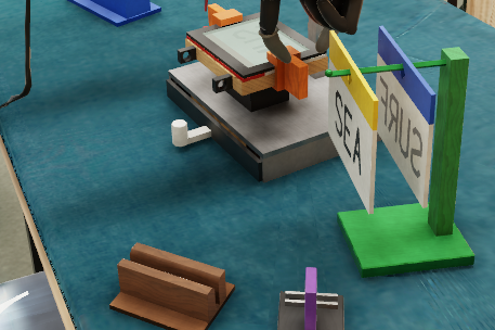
The Euclidean distance from the brown wooden rack at <152, 300> to the rectangular wooden board at <246, 86> measures 26 cm.
The brown wooden rack at <152, 300> measures 6 cm across.
The green stand at <403, 242> sits 79 cm from the camera.
